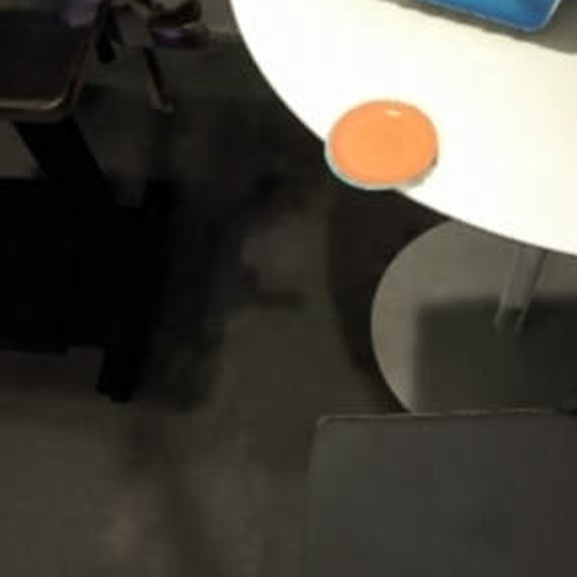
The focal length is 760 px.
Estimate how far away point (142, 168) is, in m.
2.11
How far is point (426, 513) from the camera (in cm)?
81.3
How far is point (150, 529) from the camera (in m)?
1.65
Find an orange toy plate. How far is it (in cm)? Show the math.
Position in the image: (382, 154)
Opposite edges: (328, 142), (437, 142)
Apparent span = 437 - 328 = 109 px
Real span ≈ 9.7 cm
Distance from the camera = focal length · real span / apparent span = 760 · 9.7 / 109 = 67.6 cm
